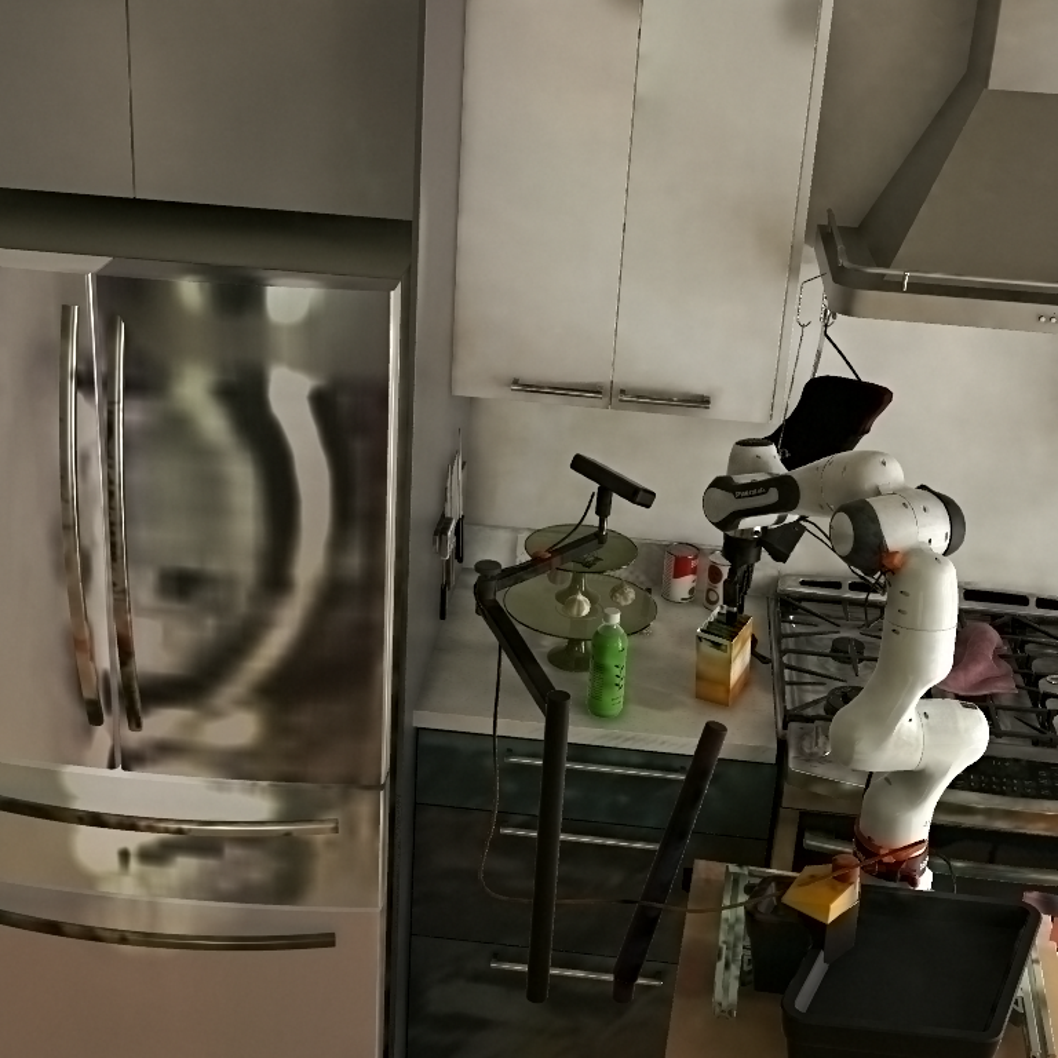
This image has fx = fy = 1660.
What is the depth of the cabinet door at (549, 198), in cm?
296.4
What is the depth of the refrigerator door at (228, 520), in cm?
260.9
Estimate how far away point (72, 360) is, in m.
2.540
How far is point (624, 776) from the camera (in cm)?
308.3
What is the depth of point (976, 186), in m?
2.912
